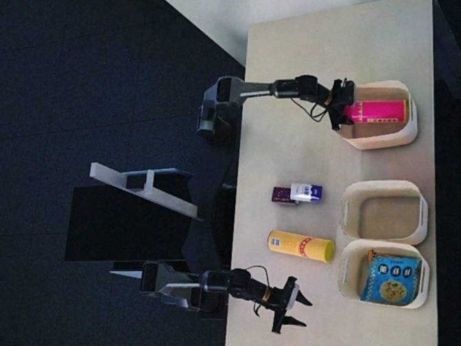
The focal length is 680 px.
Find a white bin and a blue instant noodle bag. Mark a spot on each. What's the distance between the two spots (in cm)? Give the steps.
White bin: at (376, 202), depth ≈ 216.3 cm
Blue instant noodle bag: at (403, 280), depth ≈ 196.0 cm
Difference across the image ≈ 21.6 cm
Depth difference = 216.3 - 196.0 = 20.3 cm
Distance = √(difference across the image² + depth difference²) = √(21.6² + 20.3²) = 29.6 cm
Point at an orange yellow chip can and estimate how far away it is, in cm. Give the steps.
Position in the image: (311, 250)
Opposite edges: (294, 254), (298, 234)
Apparent size = √((298 - 294)² + (254 - 234)²) = 20 px
True size ≈ 6.5 cm
Depth = focal length × true size / apparent size = 680 × 6.5 / 20 = 221.0 cm
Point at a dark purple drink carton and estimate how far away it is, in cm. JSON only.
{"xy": [280, 198], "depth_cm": 228.7}
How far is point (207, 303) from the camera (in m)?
2.203
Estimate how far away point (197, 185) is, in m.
2.457
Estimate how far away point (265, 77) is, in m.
2.497
